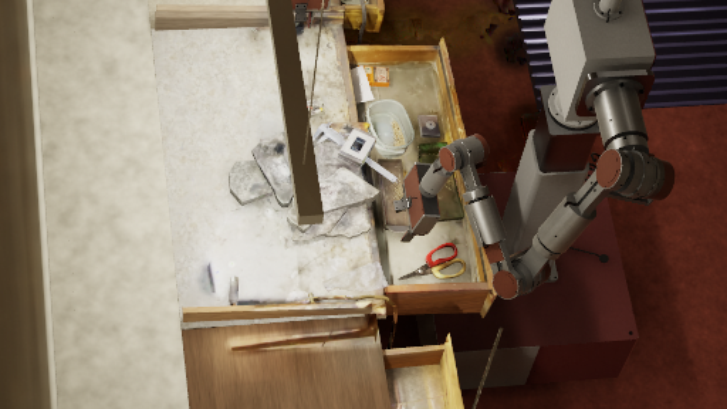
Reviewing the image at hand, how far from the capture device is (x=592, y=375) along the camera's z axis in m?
5.240

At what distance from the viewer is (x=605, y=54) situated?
407.8 centimetres

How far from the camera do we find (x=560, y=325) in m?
5.058

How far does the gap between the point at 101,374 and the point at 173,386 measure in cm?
17.1

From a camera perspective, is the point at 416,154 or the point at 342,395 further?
the point at 416,154

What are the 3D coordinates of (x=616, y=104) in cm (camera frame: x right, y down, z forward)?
(57.8, -22.8, 407.1)

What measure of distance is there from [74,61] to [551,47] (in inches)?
48.20

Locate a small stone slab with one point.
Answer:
(253, 183)

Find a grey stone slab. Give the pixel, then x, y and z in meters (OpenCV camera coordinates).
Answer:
(351,226), at (-0.030, 0.054, 4.405)

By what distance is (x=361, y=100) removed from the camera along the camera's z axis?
15.577 ft

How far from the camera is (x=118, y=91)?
455.7cm

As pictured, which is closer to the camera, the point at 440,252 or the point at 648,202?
the point at 648,202

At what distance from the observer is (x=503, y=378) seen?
5177mm

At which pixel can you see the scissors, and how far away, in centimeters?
(422, 270), 451.9 centimeters

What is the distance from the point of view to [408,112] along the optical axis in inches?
187.92

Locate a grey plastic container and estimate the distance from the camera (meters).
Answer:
[382,121], 4.739 meters

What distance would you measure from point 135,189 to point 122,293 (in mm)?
291

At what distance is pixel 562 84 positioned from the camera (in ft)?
14.043

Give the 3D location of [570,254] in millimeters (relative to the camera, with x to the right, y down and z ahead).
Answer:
(600, 146, 5181)

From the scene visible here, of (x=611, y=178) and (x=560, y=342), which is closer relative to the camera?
(x=611, y=178)

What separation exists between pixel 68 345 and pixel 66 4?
99.4cm
